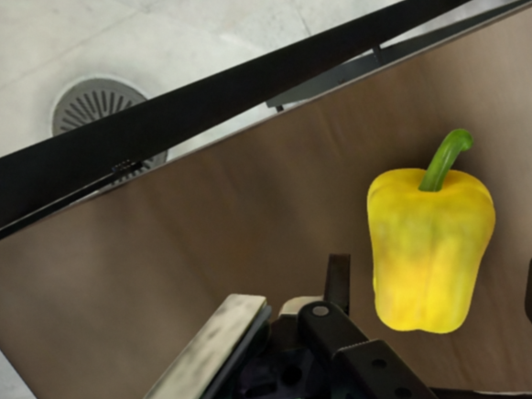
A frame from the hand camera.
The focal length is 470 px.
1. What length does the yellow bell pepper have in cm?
6.1
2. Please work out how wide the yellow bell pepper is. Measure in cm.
4.1
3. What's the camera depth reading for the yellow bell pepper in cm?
15.5
